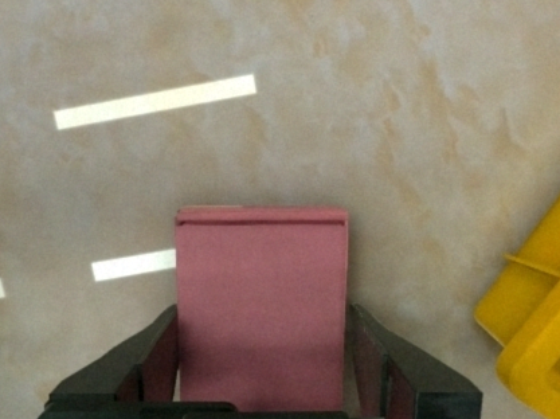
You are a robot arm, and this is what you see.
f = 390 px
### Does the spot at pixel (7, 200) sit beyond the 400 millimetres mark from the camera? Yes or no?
no

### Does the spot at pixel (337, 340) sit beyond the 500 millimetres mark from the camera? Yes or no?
no

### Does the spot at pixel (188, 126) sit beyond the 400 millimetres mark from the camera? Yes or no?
no

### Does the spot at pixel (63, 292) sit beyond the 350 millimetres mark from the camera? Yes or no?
no

